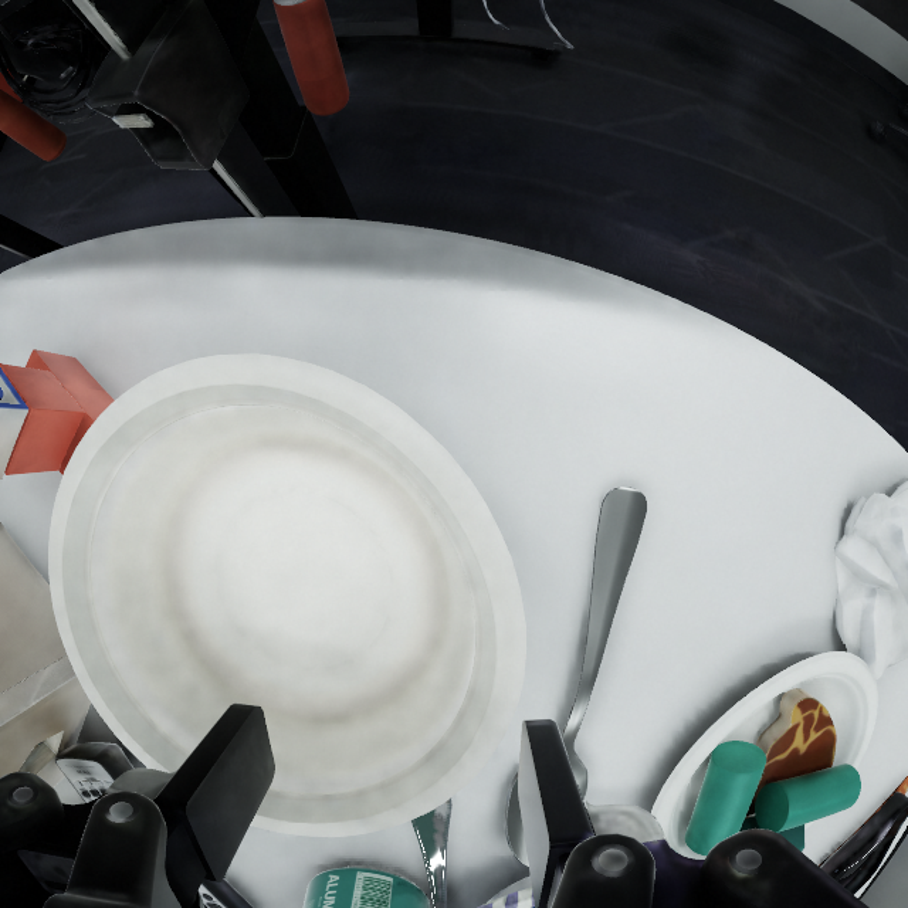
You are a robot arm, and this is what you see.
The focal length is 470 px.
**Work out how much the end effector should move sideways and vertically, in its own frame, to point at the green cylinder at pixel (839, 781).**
Right by 214 mm / down by 108 mm.

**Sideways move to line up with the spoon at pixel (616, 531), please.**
Right by 76 mm.

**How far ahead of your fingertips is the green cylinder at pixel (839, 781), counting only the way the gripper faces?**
48 mm.

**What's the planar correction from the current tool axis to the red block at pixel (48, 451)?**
Left by 138 mm / up by 63 mm.

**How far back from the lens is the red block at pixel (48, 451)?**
132 mm.

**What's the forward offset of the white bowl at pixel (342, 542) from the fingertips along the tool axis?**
78 mm.

